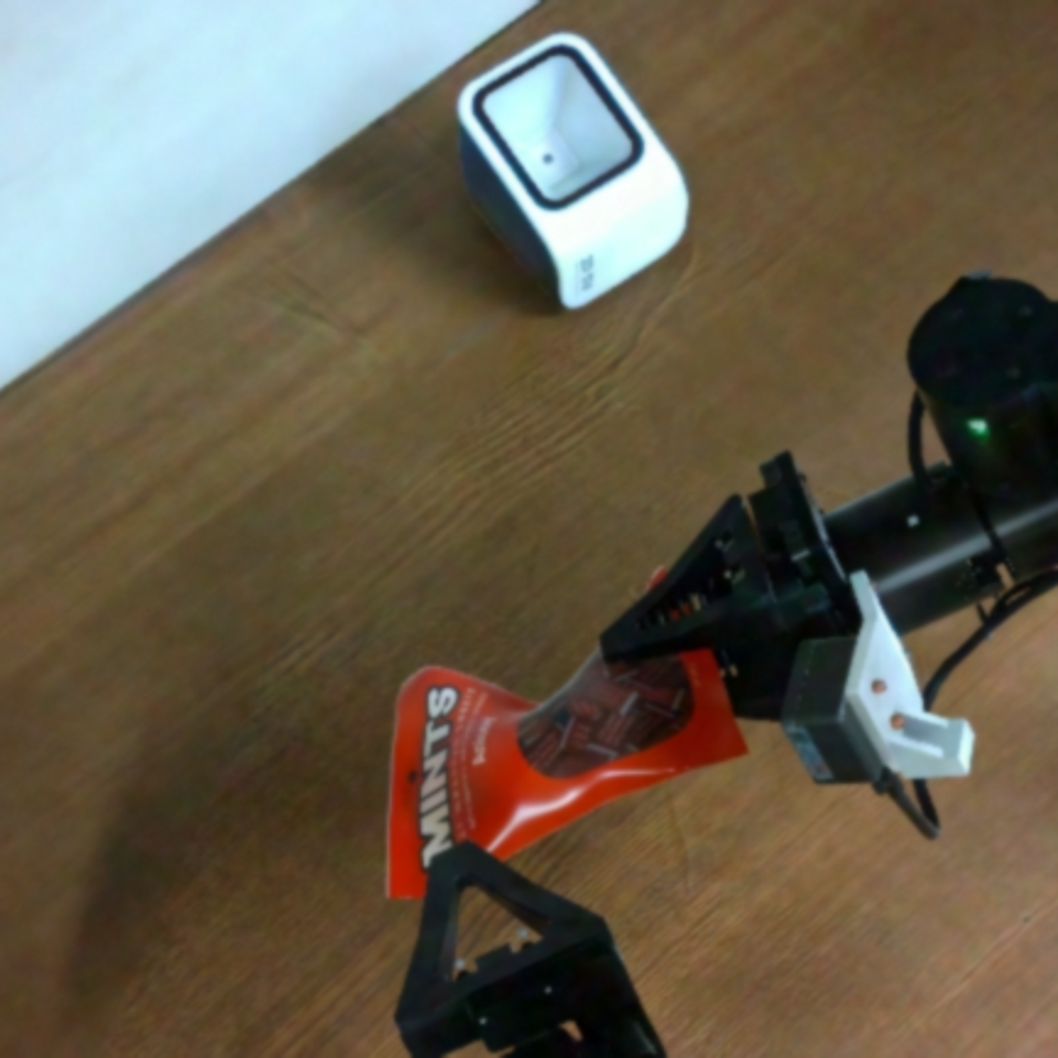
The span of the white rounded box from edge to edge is 0.105 m.
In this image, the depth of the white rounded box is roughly 1.089 m.
